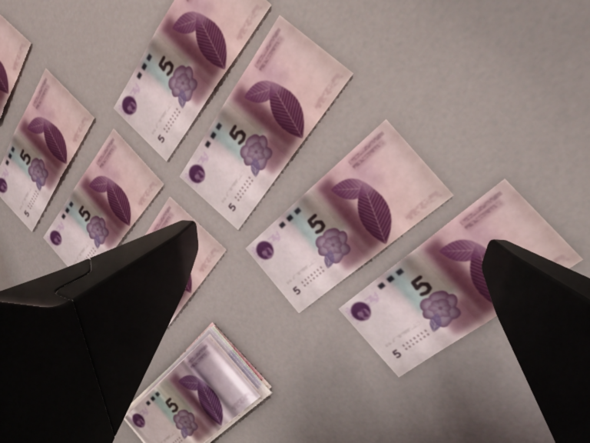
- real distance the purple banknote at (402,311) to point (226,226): 143 mm
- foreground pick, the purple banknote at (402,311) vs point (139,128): the purple banknote at (402,311)
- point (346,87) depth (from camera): 239 mm
